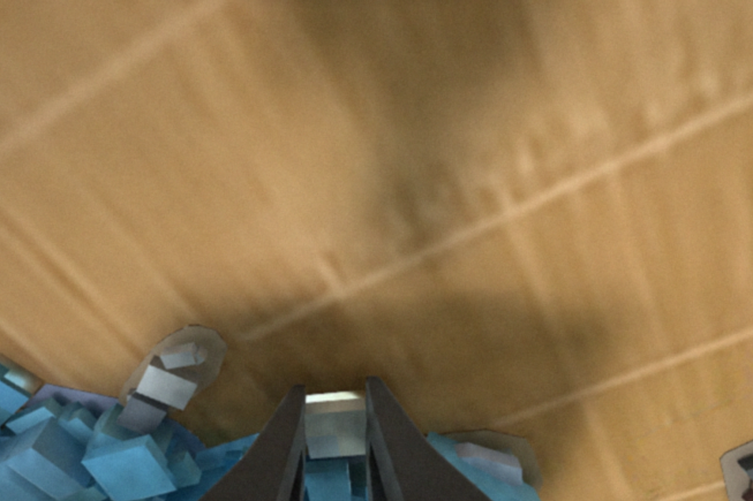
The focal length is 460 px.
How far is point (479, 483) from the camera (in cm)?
11.7
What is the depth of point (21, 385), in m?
0.109
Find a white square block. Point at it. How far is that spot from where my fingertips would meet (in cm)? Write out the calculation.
Where the fingertips would meet: pixel (336, 400), depth: about 11.2 cm
White square block: pixel (333, 418), depth: about 10.7 cm
Ahead = object depth - fingertip depth = 10.7 - 11.2 = -0.5 cm
Right of the fingertips: about -0.1 cm
Down from the fingertips: about 0.3 cm
Total distance = sqrt(ahead^2 + right^2 + down^2) = sqrt((-0.5)^2 + (-0.1)^2 + 0.3^2) = 0.6 cm
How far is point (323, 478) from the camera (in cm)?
11.5
